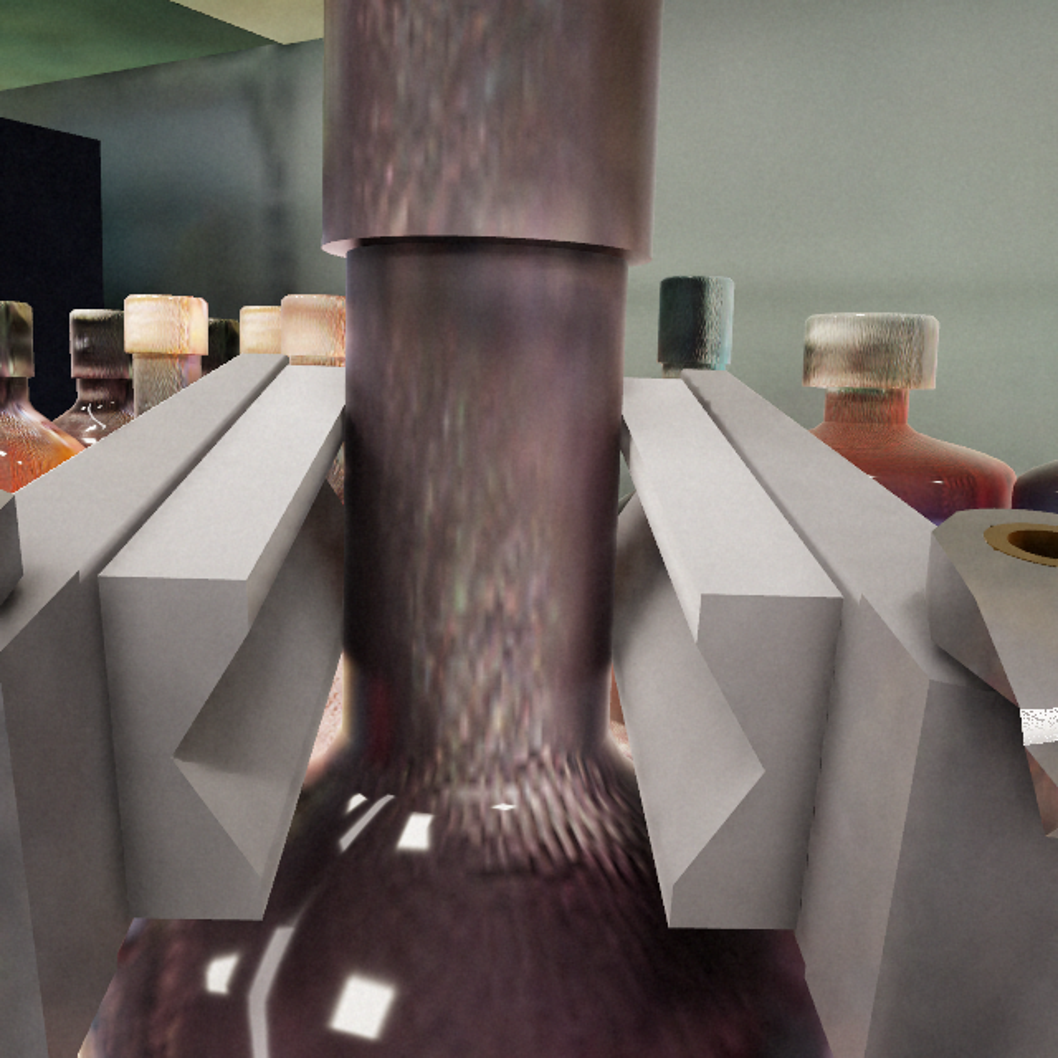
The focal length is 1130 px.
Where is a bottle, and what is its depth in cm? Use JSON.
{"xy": [696, 298], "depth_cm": 41.5}
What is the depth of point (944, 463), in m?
0.301
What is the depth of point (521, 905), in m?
0.084
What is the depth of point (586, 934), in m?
0.083
